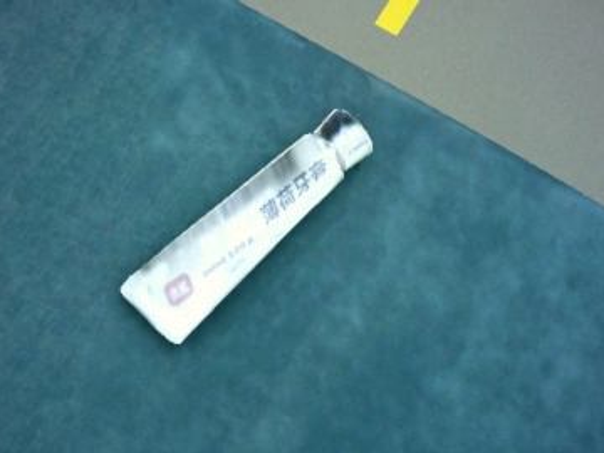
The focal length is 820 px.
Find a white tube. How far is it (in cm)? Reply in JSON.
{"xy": [274, 192], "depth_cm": 50.0}
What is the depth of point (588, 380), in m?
0.520
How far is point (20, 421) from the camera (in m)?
0.482
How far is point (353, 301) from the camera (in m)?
0.520
